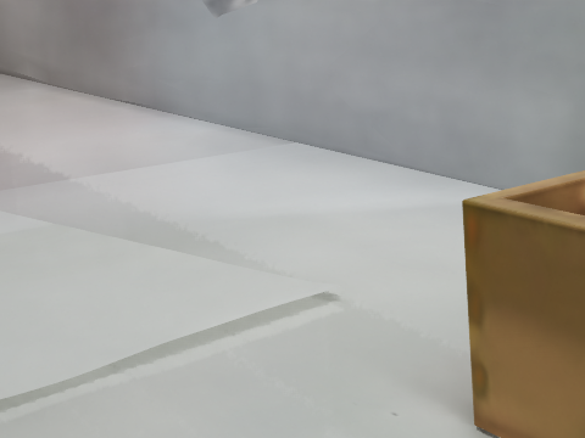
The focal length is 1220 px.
Query: Which is nearest the camera out of the white sheet at pixel (x=0, y=291) and pixel (x=434, y=144)? Answer in JSON.
Result: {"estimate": "white sheet at pixel (x=0, y=291)"}
Query: Is the camera closer to pixel (x=577, y=192) than to pixel (x=414, y=196)? Answer in JSON.
Result: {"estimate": true}
Query: closer one? pixel (x=500, y=349) / pixel (x=138, y=252)
Answer in JSON.
Result: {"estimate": "pixel (x=500, y=349)"}
